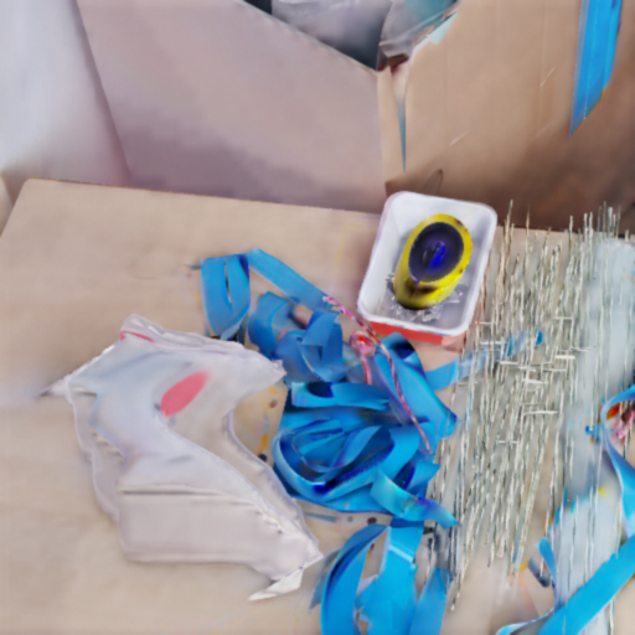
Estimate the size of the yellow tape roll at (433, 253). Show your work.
True size ≈ 11.1 cm
Opposite edges: (409, 309), (455, 217)
Size in pixels = √((455 − 409)² + (309 − 217)²) = 103 px
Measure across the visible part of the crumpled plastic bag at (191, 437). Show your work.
True size ≈ 29.9 cm
Opposite edges: (124, 319), (279, 594)
Size in pixels = √((279 − 124)² + (594 − 319)²) = 316 px
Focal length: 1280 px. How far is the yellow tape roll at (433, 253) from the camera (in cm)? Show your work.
Distance = focal length × true size / size in pixels = 1280 × 11.1 / 103 = 137.9 cm
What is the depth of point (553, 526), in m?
1.17
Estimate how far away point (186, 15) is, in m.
1.43
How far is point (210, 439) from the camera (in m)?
1.20
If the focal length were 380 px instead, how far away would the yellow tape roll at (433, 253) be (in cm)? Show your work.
Distance = focal length × true size / size in pixels = 380 × 11.1 / 103 = 41.0 cm
